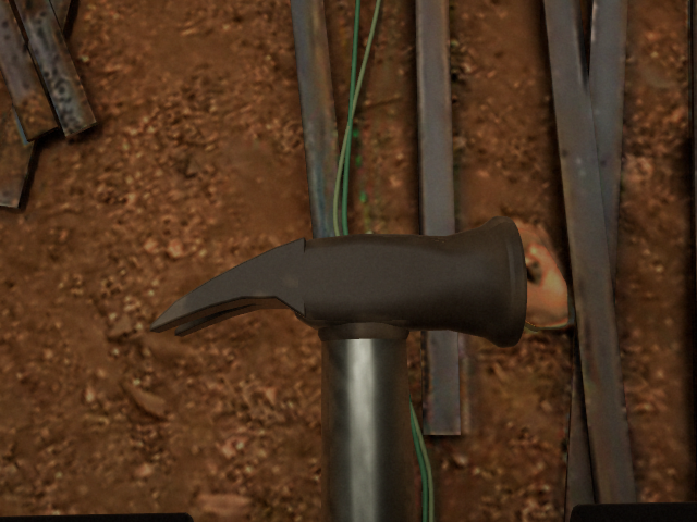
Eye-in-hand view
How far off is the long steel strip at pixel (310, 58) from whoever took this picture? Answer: 326 millimeters
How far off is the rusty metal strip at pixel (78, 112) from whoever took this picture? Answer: 325 millimeters
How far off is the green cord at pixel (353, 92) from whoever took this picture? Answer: 322 millimeters
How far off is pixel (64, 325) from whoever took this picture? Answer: 318 millimeters
